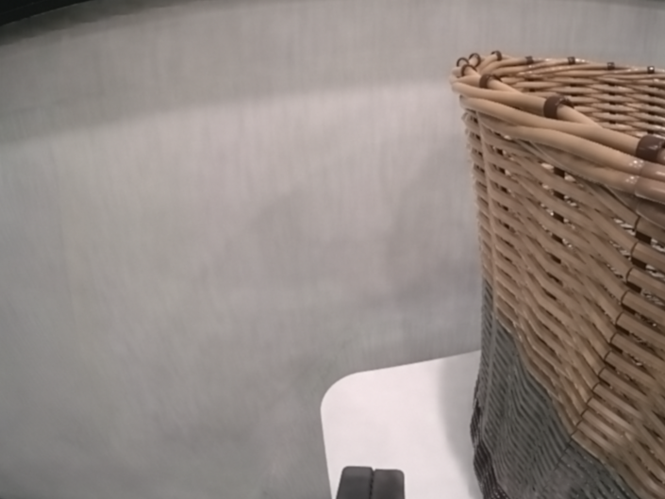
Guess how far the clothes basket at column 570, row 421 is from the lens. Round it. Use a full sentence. The image puts the clothes basket at column 570, row 421 at a depth of 16 cm.
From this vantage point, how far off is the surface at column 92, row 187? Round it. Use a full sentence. Seen from the camera, the surface at column 92, row 187 lies at a depth of 41 cm.
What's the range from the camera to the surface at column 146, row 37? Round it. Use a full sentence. The estimated depth of the surface at column 146, row 37 from the camera is 34 cm.
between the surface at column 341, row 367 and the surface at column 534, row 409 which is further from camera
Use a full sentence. When the surface at column 341, row 367 and the surface at column 534, row 409 are compared by camera distance, the farther is the surface at column 341, row 367.
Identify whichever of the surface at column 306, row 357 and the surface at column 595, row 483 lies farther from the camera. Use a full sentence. Out of the surface at column 306, row 357 and the surface at column 595, row 483, the one further from the camera is the surface at column 306, row 357.
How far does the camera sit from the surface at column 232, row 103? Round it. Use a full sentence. In camera coordinates, the surface at column 232, row 103 has a depth of 38 cm.
